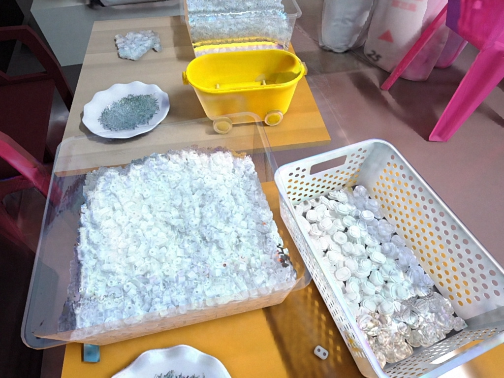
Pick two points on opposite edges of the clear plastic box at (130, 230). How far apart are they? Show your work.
Real span ≈ 30.9 cm
Opposite edges: (35, 253), (287, 194)
Span in the image = sqrt((287 - 35)^2 + (253 - 194)^2) = 259 px
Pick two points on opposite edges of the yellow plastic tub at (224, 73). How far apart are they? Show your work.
Real span ≈ 23.2 cm
Opposite edges: (182, 74), (294, 90)
Span in the image = sqrt((294 - 182)^2 + (90 - 74)^2) = 113 px
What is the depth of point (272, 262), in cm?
38.6
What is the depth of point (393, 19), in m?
1.474
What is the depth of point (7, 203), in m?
1.138
